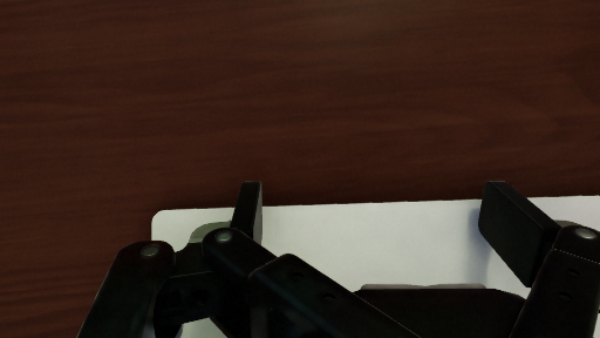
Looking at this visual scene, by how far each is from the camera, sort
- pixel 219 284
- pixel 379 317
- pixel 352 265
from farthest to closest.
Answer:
pixel 352 265, pixel 219 284, pixel 379 317

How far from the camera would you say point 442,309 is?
8.8 centimetres

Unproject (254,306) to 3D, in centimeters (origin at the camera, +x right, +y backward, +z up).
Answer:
(-1.0, -9.3, -3.1)

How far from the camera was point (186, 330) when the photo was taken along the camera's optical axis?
0.530 ft

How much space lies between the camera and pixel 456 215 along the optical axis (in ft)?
0.537

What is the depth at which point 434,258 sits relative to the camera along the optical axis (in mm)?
163

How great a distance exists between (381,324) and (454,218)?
0.330 ft

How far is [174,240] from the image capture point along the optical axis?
0.534 feet

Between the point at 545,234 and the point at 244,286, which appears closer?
the point at 244,286

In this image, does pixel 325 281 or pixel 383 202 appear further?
pixel 383 202

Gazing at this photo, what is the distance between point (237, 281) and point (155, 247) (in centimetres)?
2.5

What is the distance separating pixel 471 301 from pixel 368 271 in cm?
7.4

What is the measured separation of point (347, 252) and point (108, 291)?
0.314ft

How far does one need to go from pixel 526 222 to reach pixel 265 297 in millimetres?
89

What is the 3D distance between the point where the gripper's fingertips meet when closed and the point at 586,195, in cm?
9.3

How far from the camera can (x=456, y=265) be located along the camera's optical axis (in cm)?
16.3

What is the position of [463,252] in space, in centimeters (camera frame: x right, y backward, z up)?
(6.5, -16.3, -3.4)

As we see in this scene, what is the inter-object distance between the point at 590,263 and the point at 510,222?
0.150ft

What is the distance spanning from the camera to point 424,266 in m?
0.163

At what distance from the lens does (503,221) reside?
0.466 ft

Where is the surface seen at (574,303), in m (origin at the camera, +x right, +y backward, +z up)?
(0.055, -0.081, -0.027)

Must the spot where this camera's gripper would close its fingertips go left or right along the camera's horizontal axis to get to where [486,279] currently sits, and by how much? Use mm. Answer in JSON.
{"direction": "right", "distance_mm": 47}

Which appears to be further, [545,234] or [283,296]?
[545,234]

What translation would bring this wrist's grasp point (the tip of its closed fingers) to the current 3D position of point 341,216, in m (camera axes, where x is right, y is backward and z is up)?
(-0.011, 0.006, -0.011)

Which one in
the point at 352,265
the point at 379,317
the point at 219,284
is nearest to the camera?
the point at 379,317

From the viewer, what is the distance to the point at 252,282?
0.090 metres
